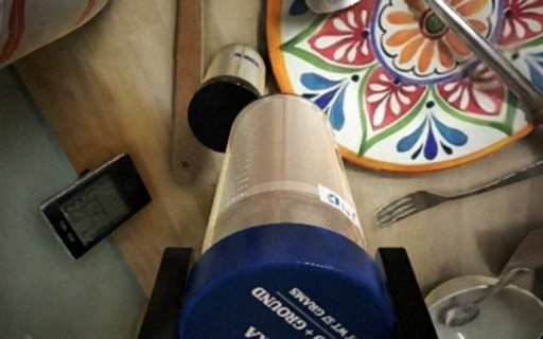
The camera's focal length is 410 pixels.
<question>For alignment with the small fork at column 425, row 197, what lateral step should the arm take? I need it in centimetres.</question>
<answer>Just about 15.4 cm right.</answer>
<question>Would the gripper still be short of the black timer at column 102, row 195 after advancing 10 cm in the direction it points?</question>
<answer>Yes</answer>
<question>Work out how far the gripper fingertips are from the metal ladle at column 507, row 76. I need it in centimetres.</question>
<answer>Around 29.8 cm to the metal ladle at column 507, row 76.</answer>
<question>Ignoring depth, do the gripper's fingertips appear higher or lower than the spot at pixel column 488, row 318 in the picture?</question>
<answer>In the picture, the gripper's fingertips appear higher than the spot at pixel column 488, row 318.</answer>
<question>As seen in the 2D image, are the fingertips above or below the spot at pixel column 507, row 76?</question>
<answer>In the 2D image, the fingertips are below the spot at pixel column 507, row 76.</answer>
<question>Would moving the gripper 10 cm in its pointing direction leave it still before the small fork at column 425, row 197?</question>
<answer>Yes</answer>
